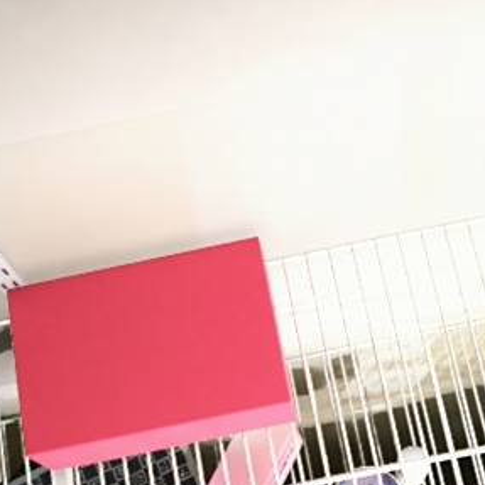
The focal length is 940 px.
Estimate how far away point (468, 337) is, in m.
1.467
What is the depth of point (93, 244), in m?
0.922
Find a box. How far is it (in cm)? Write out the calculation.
Pixel: (85, 394)
Opposite edges: (17, 382), (278, 328)
Span in pixels = sqrt((278 - 17)^2 + (382 - 328)^2) = 267 px
Real span ≈ 26.1 cm
Distance = focal length * real span / span in pixels = 940 * 26.1 / 267 = 91.9 cm
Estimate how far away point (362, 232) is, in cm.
101.3
